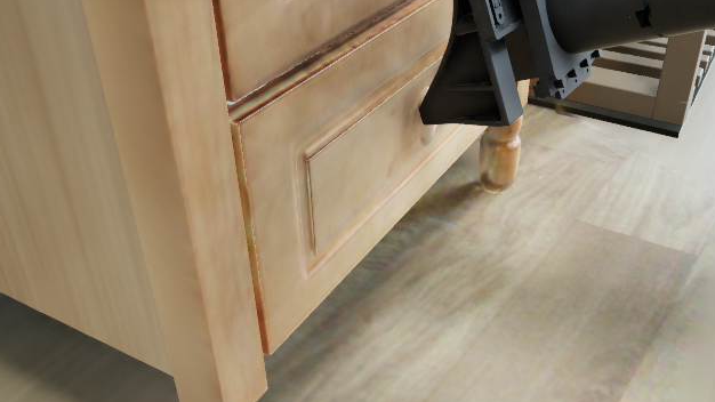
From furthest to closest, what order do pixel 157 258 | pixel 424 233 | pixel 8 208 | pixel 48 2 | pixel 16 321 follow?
pixel 424 233
pixel 16 321
pixel 8 208
pixel 157 258
pixel 48 2

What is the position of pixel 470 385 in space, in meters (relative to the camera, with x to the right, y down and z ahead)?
(0.084, 0.137, 0.529)

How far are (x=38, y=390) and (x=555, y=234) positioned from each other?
0.471 meters

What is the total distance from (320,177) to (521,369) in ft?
0.813

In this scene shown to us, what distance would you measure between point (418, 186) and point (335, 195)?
12.3cm

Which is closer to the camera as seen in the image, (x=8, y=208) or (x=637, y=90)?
(x=8, y=208)

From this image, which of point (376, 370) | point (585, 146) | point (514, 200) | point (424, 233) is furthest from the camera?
point (585, 146)

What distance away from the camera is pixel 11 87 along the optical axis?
0.337 meters

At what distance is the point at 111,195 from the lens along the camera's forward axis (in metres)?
0.338

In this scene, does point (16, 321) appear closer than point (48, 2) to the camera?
No

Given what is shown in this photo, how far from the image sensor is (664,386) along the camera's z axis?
1.715 feet

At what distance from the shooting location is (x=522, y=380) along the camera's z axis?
20.93 inches

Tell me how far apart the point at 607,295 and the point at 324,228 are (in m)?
0.308

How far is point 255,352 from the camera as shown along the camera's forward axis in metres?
0.386

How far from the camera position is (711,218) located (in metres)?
0.701

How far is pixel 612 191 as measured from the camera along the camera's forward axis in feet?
2.459

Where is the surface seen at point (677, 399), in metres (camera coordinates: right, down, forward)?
(0.231, 0.143, 0.512)

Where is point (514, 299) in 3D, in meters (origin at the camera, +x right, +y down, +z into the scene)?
(0.134, 0.085, 0.609)

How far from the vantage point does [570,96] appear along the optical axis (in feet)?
3.004

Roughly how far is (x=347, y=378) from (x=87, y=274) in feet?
0.744

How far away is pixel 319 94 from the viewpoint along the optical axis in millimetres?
376

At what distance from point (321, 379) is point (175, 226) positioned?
0.857 feet
